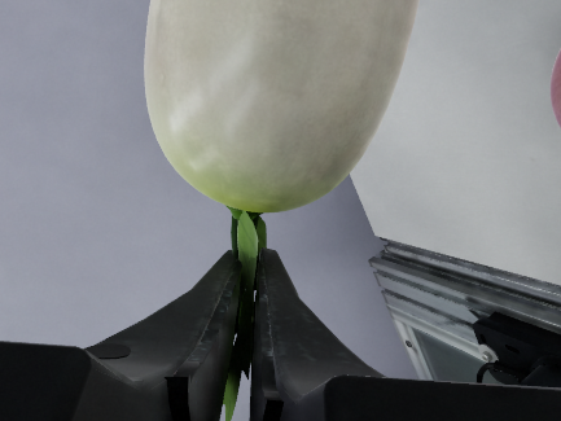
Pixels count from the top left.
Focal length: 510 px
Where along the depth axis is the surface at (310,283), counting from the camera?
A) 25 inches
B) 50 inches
A
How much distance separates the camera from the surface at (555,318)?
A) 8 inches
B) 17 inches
B
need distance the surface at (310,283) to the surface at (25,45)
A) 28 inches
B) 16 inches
B
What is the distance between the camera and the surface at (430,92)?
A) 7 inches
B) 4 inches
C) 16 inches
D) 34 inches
C
